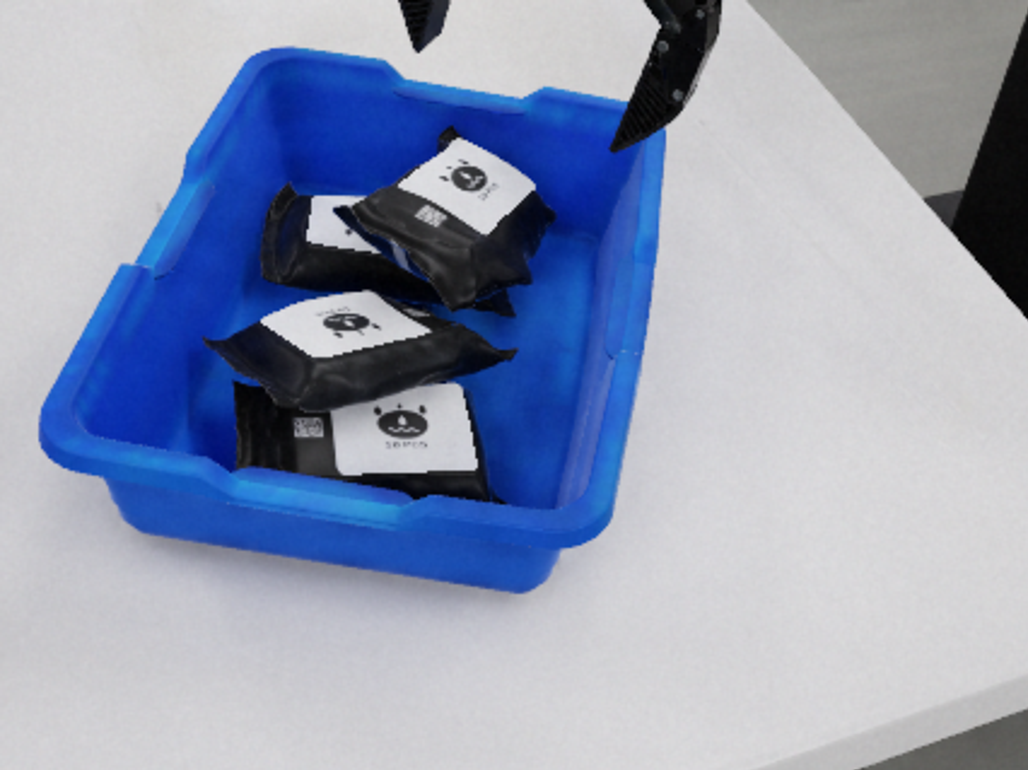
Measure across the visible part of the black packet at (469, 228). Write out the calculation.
Physical size ≈ 8.9 cm
Opposite edges: (403, 174), (532, 280)
Size in the image = √((532 - 403)² + (280 - 174)²) = 167 px
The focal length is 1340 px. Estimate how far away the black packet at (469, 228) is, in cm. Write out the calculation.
Depth = focal length × physical size / size in the image = 1340 × 8.9 / 167 = 71.4 cm
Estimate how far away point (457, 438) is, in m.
0.62
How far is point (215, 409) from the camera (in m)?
0.66
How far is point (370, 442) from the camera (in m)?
0.61
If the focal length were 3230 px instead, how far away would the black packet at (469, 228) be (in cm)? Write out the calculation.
Depth = focal length × physical size / size in the image = 3230 × 8.9 / 167 = 172.1 cm
